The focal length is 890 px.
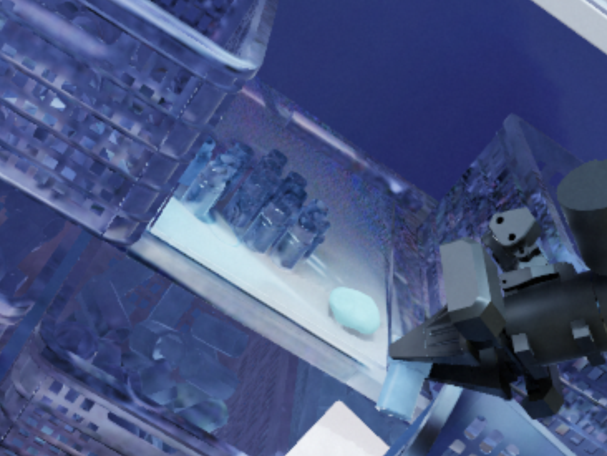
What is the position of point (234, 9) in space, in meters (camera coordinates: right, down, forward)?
(-0.090, -0.287, 1.144)

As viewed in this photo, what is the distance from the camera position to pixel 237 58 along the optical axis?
2.409 feet

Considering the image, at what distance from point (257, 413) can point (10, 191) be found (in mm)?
492

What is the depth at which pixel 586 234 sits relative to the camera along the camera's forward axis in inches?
22.31

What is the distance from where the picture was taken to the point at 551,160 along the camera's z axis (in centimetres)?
125.9

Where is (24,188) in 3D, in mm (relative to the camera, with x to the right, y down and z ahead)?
(-253, -36, 797)

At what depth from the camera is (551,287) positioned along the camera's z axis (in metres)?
0.625

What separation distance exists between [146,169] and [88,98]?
0.524 ft

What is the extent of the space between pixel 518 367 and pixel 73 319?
0.769 m

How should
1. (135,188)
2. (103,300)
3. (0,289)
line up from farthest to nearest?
(103,300), (0,289), (135,188)

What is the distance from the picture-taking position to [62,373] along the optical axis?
952 millimetres

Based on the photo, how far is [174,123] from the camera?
75.5 centimetres

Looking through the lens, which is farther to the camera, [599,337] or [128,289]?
[128,289]

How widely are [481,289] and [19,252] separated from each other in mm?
806

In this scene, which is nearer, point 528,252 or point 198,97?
point 528,252

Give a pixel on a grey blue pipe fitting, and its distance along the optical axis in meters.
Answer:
(398, 387), 0.662 meters

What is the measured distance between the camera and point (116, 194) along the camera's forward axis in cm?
79.9

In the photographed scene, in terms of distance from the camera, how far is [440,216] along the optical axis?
1.268 meters
